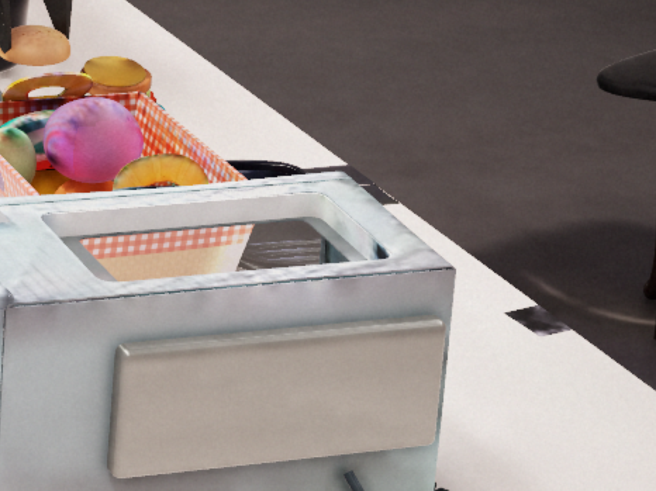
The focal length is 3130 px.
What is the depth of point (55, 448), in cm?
202.0
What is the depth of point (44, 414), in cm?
200.8
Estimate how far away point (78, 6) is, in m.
3.23
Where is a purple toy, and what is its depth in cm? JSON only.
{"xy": [89, 137], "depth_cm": 255.6}
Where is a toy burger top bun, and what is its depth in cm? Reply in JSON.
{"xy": [30, 47], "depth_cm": 283.7}
